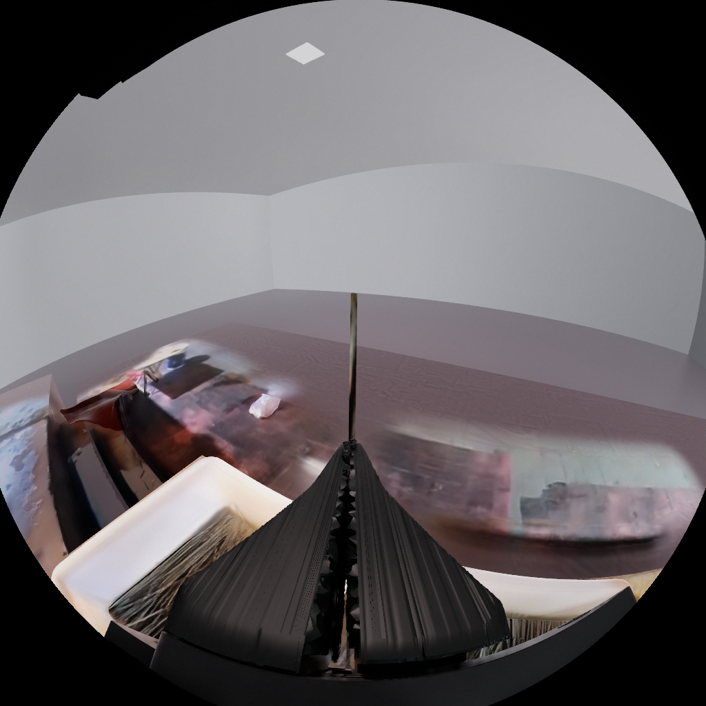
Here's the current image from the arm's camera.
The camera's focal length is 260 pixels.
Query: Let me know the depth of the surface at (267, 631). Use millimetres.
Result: 17 millimeters.
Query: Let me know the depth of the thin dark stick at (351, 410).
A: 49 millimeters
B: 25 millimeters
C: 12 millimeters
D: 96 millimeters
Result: D
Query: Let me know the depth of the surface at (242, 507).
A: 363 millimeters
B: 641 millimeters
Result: A
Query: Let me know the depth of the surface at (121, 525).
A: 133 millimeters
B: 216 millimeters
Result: B
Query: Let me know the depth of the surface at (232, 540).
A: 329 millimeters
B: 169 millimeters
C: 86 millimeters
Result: A
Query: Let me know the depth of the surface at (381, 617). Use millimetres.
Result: 20 millimeters.
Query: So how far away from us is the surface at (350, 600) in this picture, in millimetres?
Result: 25 millimeters.
